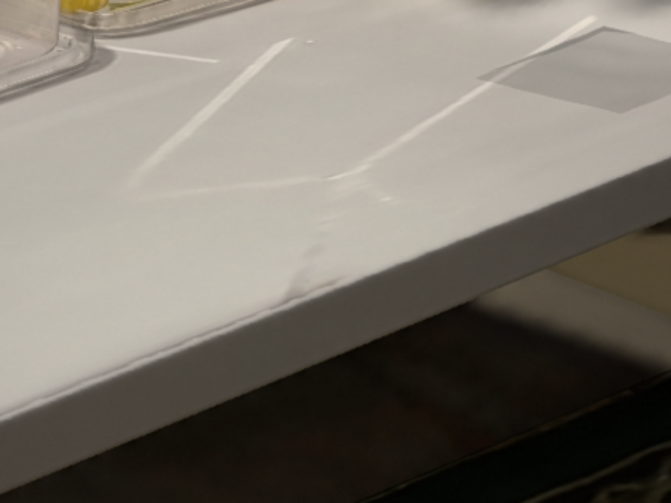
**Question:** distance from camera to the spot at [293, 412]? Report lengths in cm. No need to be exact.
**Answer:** 142

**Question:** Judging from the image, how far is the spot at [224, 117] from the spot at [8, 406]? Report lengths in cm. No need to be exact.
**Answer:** 19

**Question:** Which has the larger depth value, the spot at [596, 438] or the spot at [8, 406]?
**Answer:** spot at [596, 438]

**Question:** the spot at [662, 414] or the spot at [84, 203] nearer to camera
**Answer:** spot at [84, 203]

